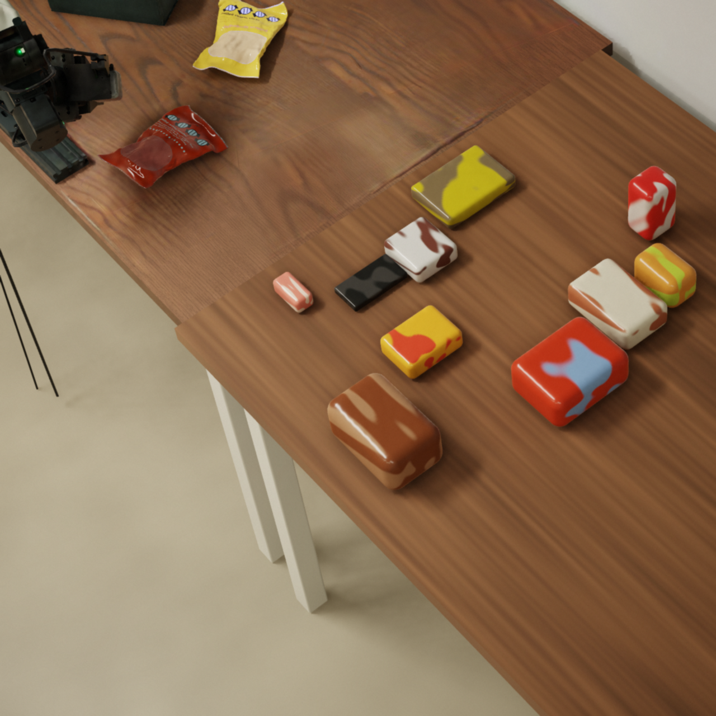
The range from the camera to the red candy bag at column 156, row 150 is 2.67 metres.
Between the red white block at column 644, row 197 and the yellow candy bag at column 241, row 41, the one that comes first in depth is the red white block.
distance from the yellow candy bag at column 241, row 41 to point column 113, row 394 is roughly 0.85 metres
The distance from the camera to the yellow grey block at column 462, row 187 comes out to 2.56 metres.
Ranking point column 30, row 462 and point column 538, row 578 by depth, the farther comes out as point column 30, row 462.
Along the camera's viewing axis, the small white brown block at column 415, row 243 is 2.50 metres out.
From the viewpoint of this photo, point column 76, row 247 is 3.63 metres away.
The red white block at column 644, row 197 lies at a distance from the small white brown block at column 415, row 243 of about 0.32 metres.
